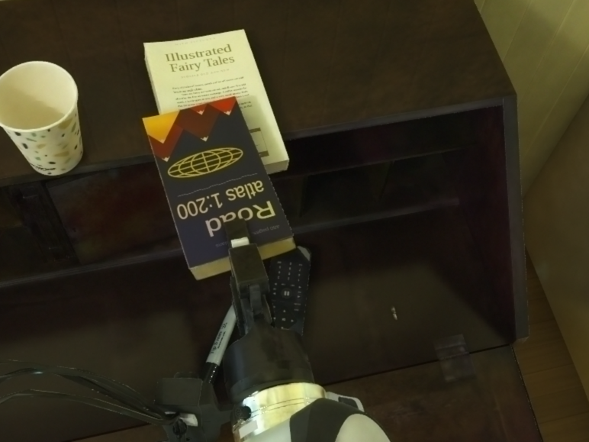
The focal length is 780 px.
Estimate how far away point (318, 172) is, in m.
1.03
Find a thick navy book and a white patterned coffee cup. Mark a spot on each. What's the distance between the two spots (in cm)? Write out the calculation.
Thick navy book: at (201, 171), depth ≈ 81.8 cm
White patterned coffee cup: at (35, 91), depth ≈ 84.6 cm
Offset in the image plane ≈ 20.3 cm
Depth offset = 84.6 − 81.8 = 2.8 cm
Total distance = √(offset in the image plane² + depth offset²) = √(20.3² + 2.8²) = 20.5 cm
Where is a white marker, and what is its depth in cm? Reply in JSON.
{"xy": [226, 331], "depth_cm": 103.0}
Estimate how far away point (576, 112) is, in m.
1.68
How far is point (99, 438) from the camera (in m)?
0.97
